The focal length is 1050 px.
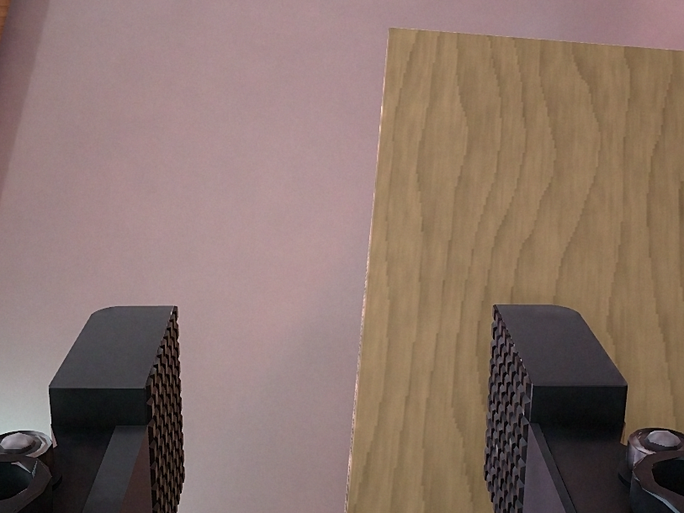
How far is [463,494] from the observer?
0.451ft

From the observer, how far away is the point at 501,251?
15.2 centimetres

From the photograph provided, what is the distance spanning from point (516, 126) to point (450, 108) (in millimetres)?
10

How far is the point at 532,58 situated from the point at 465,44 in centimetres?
1.1

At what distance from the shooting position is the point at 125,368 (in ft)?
0.276

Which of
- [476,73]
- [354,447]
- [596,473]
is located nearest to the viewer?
[596,473]

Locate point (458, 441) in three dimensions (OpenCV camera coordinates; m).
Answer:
(0.015, 0.025, 0.140)

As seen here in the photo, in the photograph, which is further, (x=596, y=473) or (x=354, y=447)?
(x=354, y=447)

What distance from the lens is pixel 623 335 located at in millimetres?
147

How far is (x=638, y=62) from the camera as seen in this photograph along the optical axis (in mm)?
166

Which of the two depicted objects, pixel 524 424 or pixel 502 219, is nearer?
pixel 524 424

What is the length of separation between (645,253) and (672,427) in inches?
1.01

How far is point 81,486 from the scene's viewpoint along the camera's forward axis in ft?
0.239

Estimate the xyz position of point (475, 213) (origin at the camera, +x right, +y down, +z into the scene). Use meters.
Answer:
(0.020, -0.006, 0.154)

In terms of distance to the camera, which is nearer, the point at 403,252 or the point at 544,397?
the point at 544,397

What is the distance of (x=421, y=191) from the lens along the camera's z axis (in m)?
0.156

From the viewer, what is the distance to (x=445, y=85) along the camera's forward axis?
16.3 cm

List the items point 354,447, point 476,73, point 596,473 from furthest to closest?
point 476,73
point 354,447
point 596,473

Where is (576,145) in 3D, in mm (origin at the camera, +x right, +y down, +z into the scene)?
(35, -17, 159)

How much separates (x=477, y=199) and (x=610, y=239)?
20 millimetres

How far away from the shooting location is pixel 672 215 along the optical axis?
155mm

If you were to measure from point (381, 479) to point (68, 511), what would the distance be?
73 millimetres
